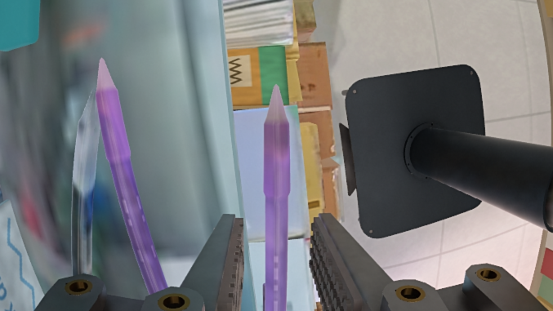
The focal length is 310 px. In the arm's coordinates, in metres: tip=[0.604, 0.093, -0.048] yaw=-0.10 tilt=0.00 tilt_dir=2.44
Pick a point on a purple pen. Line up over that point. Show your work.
Purple pen: pixel (275, 124)
Where the gripper would land: (275, 230)
Offset right in the picture ≈ 0.000 m
Offset up in the picture ≈ 0.043 m
Picture right, in the arm's axes = (cos(yaw), sin(yaw)) = (cos(-0.10), sin(-0.10)) = (0.995, -0.100)
Picture up, in the arm's axes = (-sin(yaw), cos(yaw)) = (0.100, 0.995)
Move = offset right · picture right + offset up · picture up = 0.000 · (0.995, -0.100) + 0.043 · (0.100, 0.995) = (0.004, 0.043) m
Goal = tip + move = (0.604, 0.093) + (0.004, 0.043) = (0.608, 0.136) m
Length of the move = √(0.004² + 0.043²) = 0.043 m
Lined up before the move (within 0.02 m)? 0.043 ≥ 0.02, so no
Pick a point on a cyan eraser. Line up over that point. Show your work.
Cyan eraser: pixel (10, 22)
Where the gripper would land: (275, 230)
Offset right in the picture ≈ -0.132 m
Offset up in the picture ≈ 0.094 m
Picture right, in the arm's axes = (cos(yaw), sin(yaw)) = (cos(-0.10), sin(-0.10)) = (0.995, -0.100)
Picture up, in the arm's axes = (-sin(yaw), cos(yaw)) = (0.100, 0.995)
Move = offset right · picture right + offset up · picture up = -0.132 · (0.995, -0.100) + 0.094 · (0.100, 0.995) = (-0.122, 0.107) m
Goal = tip + move = (0.604, 0.093) + (-0.122, 0.107) = (0.482, 0.200) m
Length of the move = √((-0.122)² + 0.107²) = 0.162 m
Lined up before the move (within 0.02 m)? 0.162 ≥ 0.02, so no
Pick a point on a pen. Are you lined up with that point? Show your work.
Pen: pixel (89, 162)
Where the gripper would land: (275, 230)
Offset right in the picture ≈ -0.081 m
Offset up in the picture ≈ 0.026 m
Picture right, in the arm's axes = (cos(yaw), sin(yaw)) = (cos(-0.10), sin(-0.10)) = (0.995, -0.100)
Picture up, in the arm's axes = (-sin(yaw), cos(yaw)) = (0.100, 0.995)
Move = offset right · picture right + offset up · picture up = -0.081 · (0.995, -0.100) + 0.026 · (0.100, 0.995) = (-0.078, 0.034) m
Goal = tip + move = (0.604, 0.093) + (-0.078, 0.034) = (0.526, 0.127) m
Length of the move = √((-0.078)² + 0.034²) = 0.085 m
Lined up (within 0.02 m)? 0.085 ≥ 0.02, so no
